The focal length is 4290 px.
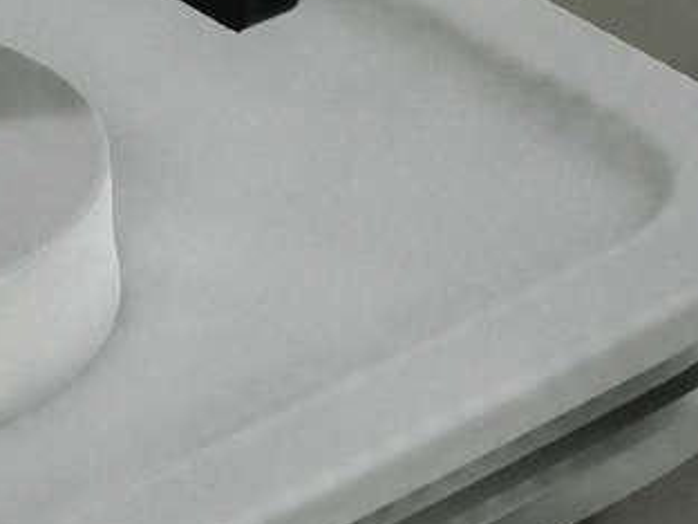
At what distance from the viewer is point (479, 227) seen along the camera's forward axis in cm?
38.8

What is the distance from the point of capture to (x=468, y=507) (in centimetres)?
36.6

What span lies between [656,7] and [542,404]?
12.1 centimetres

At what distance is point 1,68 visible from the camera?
0.385 metres

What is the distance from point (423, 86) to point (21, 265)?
6.3 centimetres

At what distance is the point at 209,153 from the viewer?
1.308 ft

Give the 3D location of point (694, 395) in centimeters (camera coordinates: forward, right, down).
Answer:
(38.8, 3.1, 1.2)

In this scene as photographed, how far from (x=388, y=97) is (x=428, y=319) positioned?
0.126 ft

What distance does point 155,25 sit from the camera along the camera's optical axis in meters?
0.419

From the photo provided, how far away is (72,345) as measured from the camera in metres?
0.368

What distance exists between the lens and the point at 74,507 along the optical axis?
348 mm

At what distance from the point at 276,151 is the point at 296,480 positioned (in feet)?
0.185

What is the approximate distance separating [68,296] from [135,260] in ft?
0.062

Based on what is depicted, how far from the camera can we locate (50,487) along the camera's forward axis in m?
0.354

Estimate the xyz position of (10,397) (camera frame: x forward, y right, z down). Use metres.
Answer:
(0.363, -0.029, 0.011)

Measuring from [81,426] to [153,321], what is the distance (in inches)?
0.67

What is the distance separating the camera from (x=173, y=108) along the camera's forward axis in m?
0.406

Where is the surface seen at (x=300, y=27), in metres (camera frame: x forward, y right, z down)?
(0.418, -0.005, -0.023)
